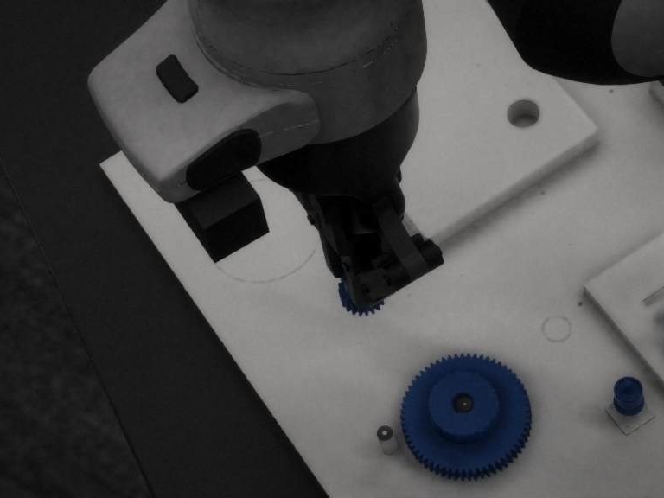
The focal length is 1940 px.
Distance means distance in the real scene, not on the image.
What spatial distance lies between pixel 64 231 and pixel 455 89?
0.720ft

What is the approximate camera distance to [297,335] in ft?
3.175

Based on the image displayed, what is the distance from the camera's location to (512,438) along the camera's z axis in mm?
912

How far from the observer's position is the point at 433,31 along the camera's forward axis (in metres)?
1.028

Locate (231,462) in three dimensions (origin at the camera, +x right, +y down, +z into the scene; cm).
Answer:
(-4.9, 10.4, 94.6)

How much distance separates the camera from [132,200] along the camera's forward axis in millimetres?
1022

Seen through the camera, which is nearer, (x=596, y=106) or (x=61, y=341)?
(x=596, y=106)

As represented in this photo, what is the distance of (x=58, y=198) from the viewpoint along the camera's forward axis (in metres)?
1.038

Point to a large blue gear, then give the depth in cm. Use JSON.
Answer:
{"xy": [477, 380], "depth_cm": 91.8}

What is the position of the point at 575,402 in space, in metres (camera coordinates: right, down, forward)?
(0.116, 0.073, 0.927)

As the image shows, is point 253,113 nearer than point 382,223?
Yes

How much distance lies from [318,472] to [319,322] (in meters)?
0.081

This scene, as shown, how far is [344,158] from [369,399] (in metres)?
0.207

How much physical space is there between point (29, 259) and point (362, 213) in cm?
115.0

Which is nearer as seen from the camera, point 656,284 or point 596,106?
point 656,284

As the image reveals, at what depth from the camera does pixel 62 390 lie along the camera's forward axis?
1832 millimetres

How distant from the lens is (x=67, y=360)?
1.847 m

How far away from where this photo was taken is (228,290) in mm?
987
